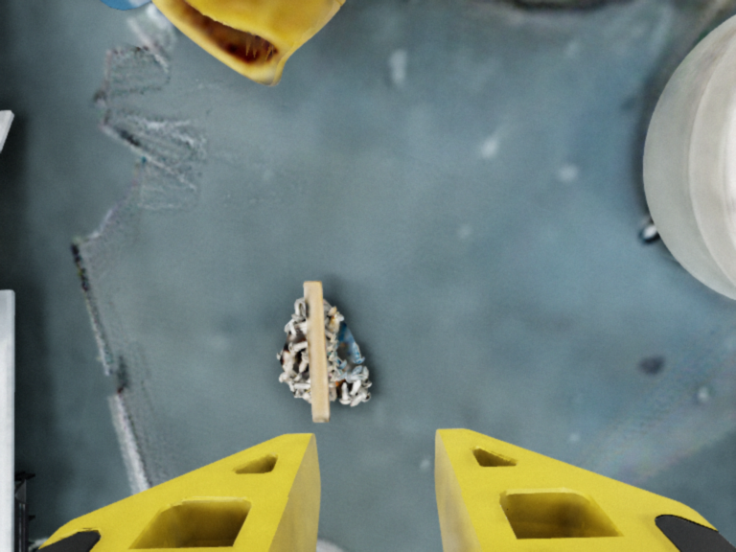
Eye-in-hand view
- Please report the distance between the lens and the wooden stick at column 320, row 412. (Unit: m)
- about 0.181 meters
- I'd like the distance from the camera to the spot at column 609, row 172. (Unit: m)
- about 0.175 meters
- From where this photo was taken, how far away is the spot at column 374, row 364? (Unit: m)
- about 0.192 meters
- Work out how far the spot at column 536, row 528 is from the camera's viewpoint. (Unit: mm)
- about 73 millimeters
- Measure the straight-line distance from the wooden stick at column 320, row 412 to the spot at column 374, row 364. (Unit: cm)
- about 2.4 centimeters
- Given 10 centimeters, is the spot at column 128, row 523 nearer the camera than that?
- yep
